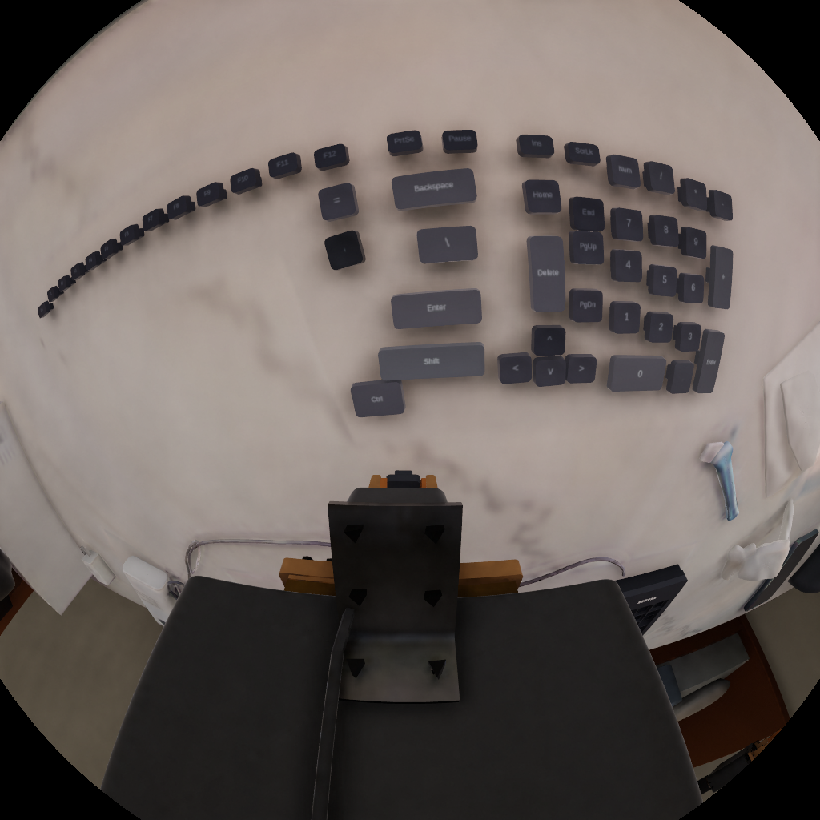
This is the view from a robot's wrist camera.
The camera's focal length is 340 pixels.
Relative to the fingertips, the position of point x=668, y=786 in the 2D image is lower.
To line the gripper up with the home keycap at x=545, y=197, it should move 0.061 m to the right and 0.130 m up.
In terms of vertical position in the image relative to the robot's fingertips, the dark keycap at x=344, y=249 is further up.
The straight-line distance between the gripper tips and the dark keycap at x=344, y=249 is 0.111 m.
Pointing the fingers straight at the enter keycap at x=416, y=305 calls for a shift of 0.006 m to the right and 0.078 m up.
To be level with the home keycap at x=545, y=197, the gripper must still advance 0.025 m.
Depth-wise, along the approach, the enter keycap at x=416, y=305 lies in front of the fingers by 0.027 m.
